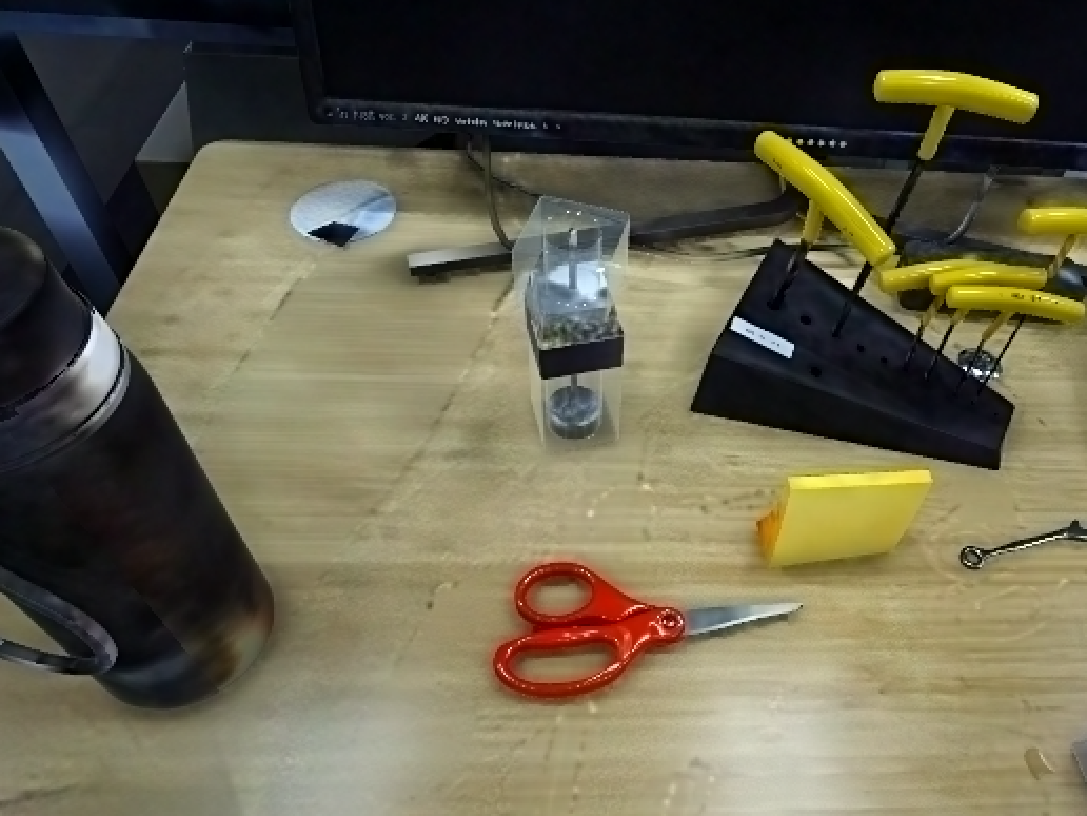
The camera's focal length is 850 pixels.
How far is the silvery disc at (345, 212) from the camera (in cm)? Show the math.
Actual size ≈ 7.7 cm
Opposite edges: (290, 212), (395, 212)
Size in the image = 395 - 290 = 105 px
Depth = focal length * actual size / size in the image = 850 * 7.7 / 105 = 62.3 cm
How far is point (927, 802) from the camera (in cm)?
40.5
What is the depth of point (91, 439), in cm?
28.3
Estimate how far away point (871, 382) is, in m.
0.540
